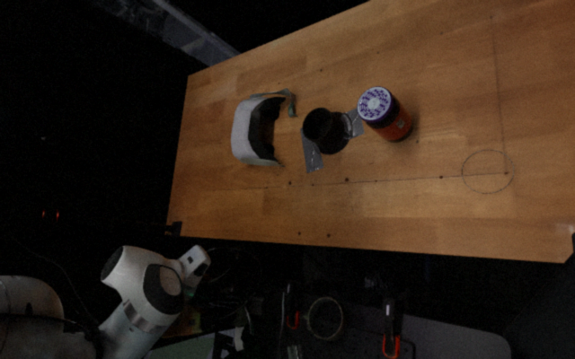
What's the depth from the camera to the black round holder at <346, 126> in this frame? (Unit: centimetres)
Roughly 76cm.
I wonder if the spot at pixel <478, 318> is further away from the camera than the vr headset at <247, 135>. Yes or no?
Yes.
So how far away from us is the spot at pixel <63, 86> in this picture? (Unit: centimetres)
Depth: 95cm.
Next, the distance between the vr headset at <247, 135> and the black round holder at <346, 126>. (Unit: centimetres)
~26cm
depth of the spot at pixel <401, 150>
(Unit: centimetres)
67cm.
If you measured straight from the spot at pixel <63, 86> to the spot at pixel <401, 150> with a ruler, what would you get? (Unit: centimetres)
95cm or so.
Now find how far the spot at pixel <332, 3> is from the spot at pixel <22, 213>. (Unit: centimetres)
I'd say 112cm.
